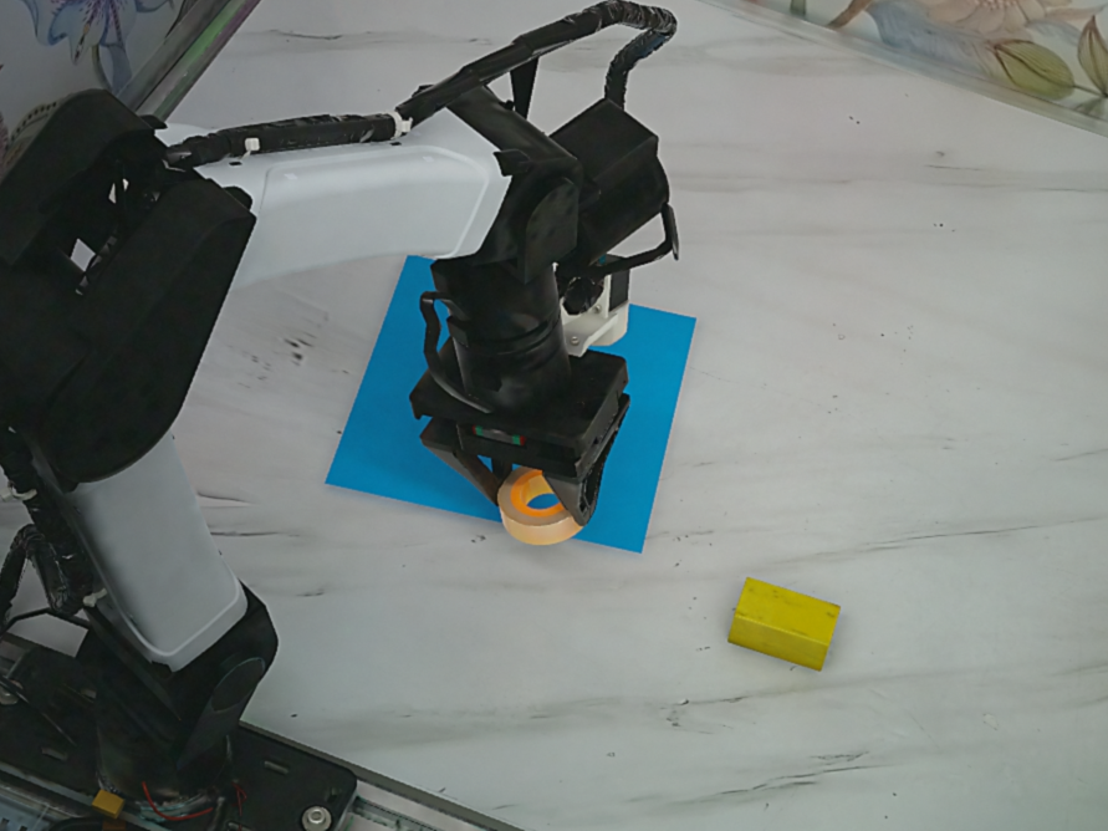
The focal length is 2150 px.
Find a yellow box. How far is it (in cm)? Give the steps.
Pixel: (801, 640)
Endpoints: (736, 609), (831, 639)
Size in pixels = sqrt((831 - 736)^2 + (639 - 609)^2) = 100 px
Physical size ≈ 5.8 cm
Distance = focal length * physical size / size in pixels = 2150 * 5.8 / 100 = 124.7 cm
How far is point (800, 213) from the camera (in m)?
1.503
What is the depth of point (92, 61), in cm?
150.9
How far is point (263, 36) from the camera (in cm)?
154.7
